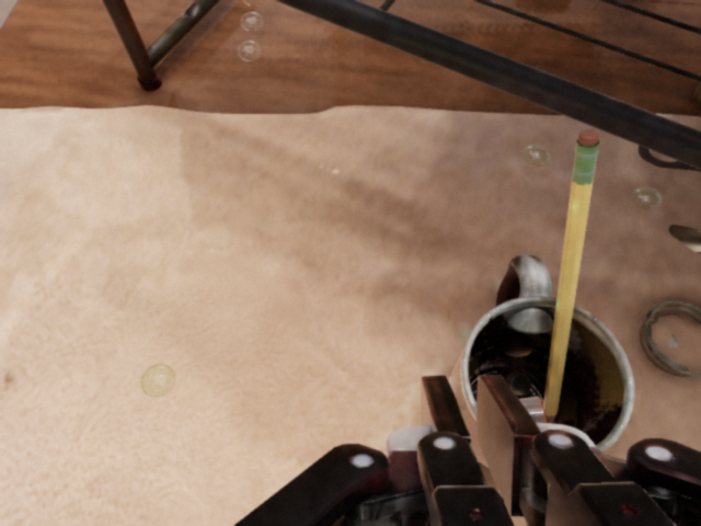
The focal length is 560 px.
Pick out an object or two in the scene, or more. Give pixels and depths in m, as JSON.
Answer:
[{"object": "metal spoon", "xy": [682, 233], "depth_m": 0.367}, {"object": "yellow pencil", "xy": [555, 375], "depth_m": 0.275}, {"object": "thin round ring", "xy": [696, 313], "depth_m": 0.340}, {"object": "glass gem", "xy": [164, 376], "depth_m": 0.328}, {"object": "dark wire rack", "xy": [403, 37], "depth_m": 0.264}]

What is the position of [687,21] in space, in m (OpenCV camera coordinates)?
(0.284, -0.203, 0.468)

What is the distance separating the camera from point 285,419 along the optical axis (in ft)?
1.055

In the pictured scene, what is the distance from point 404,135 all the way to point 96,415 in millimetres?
277

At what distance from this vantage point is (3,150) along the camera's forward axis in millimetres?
413

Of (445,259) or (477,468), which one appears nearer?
(477,468)

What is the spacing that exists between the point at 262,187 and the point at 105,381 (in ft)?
0.530

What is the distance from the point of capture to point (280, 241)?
373mm

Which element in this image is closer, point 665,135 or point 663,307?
point 665,135

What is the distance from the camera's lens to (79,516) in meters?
0.301

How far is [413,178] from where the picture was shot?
0.391 metres

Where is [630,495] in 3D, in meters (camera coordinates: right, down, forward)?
(0.047, 0.039, 0.094)

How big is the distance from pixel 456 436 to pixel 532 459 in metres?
0.018

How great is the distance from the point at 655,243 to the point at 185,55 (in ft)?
1.259

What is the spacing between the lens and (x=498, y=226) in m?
0.375

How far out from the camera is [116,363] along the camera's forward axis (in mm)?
339

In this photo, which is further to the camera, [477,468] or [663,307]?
[663,307]

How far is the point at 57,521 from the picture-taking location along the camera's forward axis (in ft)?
0.987
